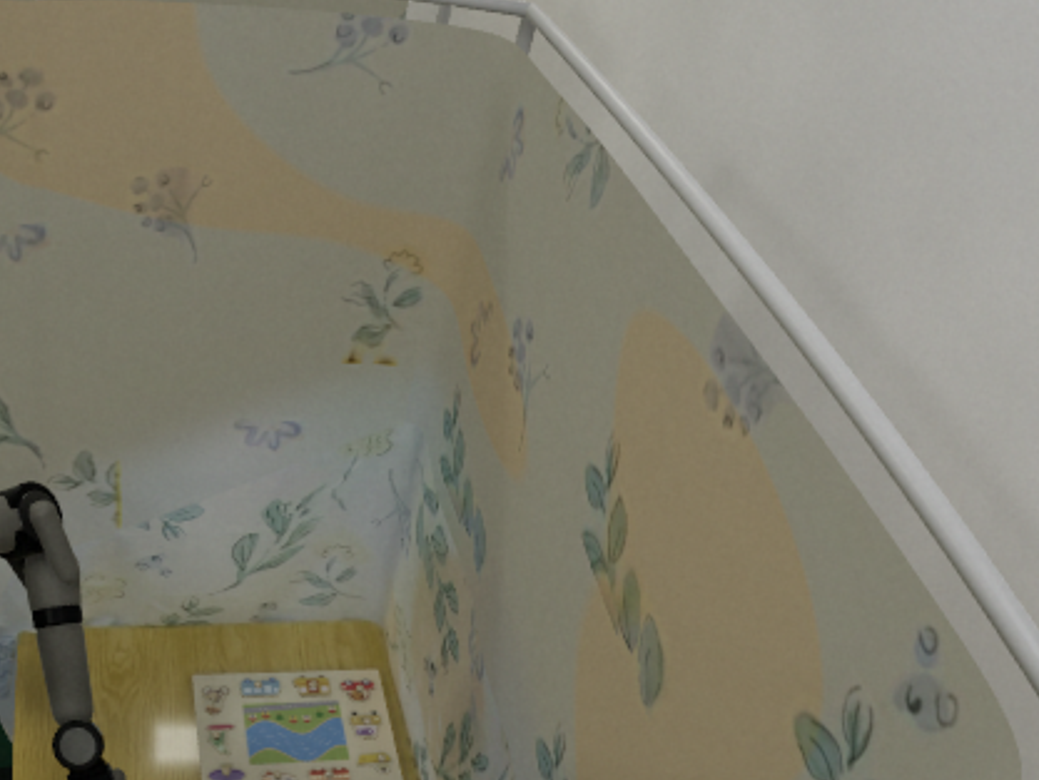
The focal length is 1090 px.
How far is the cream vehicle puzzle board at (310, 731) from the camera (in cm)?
166.3
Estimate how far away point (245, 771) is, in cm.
151.6
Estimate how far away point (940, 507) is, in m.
0.593
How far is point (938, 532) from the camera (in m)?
0.588
